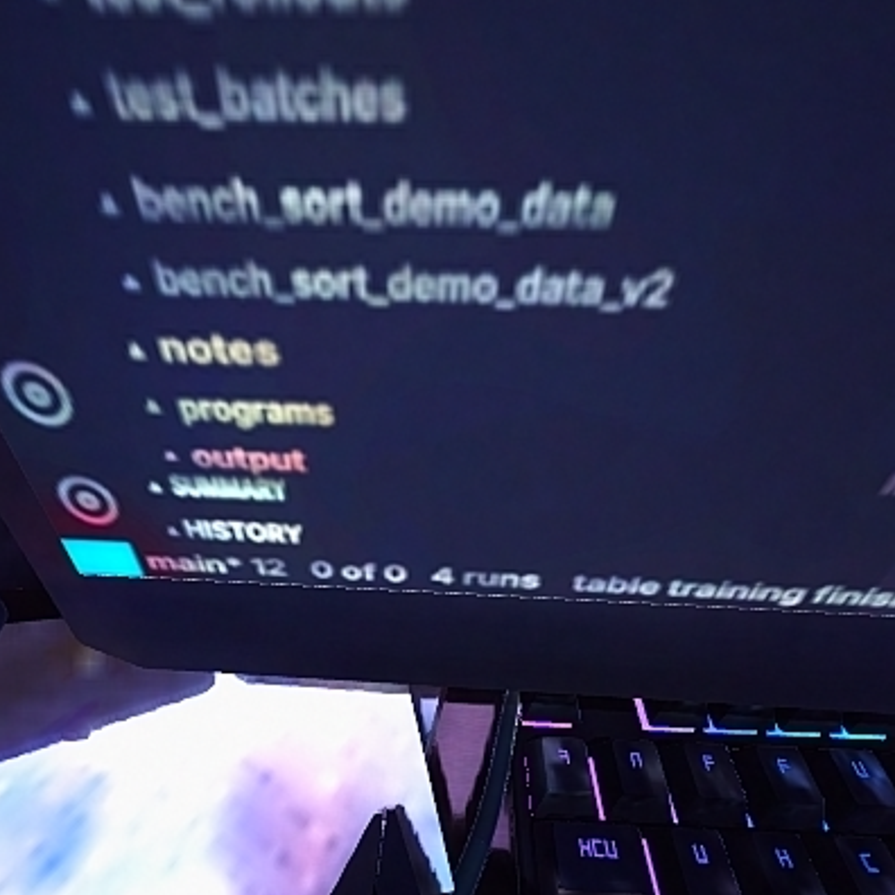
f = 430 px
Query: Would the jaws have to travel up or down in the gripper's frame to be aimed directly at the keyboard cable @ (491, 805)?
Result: down
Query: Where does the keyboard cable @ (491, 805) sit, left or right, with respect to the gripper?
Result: right
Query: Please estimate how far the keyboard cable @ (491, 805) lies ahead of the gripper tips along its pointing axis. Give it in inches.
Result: 0.7 inches
